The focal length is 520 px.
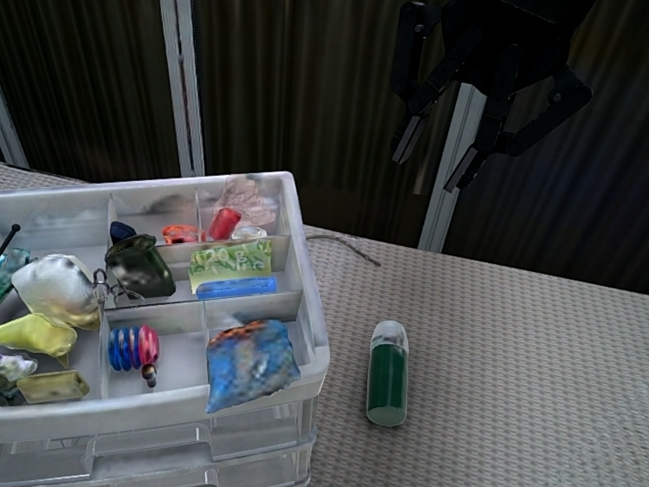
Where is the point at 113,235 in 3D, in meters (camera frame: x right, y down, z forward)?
(-0.136, -0.005, 0.331)

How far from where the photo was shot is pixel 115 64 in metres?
0.813

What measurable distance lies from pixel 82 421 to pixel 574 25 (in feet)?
1.163

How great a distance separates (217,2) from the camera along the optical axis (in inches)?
27.36

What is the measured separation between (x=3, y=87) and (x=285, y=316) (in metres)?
0.993

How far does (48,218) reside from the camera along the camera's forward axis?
34.9cm

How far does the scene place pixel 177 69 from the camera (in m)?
0.749

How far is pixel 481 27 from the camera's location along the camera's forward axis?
1.109 feet

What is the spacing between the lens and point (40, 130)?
40.94 inches

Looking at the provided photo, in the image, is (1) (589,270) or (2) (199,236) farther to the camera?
(1) (589,270)

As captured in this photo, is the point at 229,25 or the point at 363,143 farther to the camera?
the point at 363,143

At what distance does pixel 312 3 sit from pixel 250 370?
58.0 cm

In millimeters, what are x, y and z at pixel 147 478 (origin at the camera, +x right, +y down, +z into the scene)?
(-112, 149, 326)

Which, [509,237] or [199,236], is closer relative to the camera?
[199,236]

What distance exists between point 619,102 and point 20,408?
78.7 centimetres

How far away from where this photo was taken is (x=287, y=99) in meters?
0.796

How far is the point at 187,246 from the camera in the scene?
334mm
